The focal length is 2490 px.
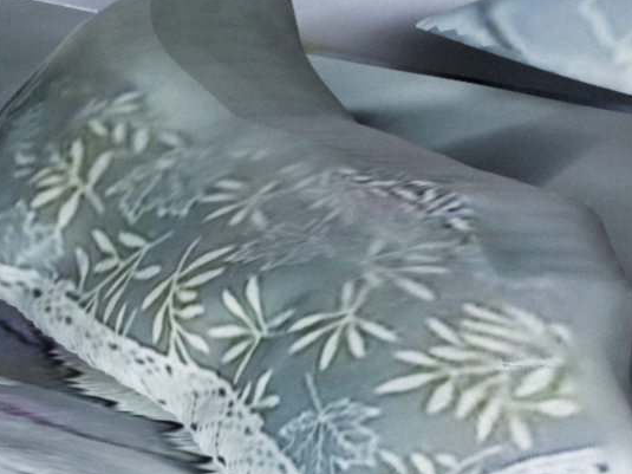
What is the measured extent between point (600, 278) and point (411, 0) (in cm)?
59.1

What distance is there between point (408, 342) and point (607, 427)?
0.211 feet

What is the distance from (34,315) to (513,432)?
0.593ft

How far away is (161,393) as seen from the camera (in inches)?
28.91

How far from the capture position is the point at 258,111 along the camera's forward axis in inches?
32.13

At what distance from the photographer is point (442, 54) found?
119.7 cm

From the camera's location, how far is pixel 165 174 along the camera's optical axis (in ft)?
2.569

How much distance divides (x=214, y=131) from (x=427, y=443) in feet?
0.567

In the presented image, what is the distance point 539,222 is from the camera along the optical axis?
0.745m

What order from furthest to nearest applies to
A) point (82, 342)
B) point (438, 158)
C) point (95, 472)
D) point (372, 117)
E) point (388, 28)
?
point (388, 28)
point (372, 117)
point (438, 158)
point (82, 342)
point (95, 472)

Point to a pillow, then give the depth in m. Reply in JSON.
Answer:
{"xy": [187, 227], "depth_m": 0.758}

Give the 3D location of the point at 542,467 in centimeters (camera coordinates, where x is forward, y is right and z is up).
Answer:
(67.2, 6.1, -6.2)

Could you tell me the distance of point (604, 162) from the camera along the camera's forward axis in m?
1.041

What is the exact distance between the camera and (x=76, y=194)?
0.788 m

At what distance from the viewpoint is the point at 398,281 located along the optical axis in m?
0.698

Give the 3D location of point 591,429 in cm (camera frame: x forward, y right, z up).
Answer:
(69.2, 7.6, -5.3)

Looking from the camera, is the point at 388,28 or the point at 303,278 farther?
the point at 388,28
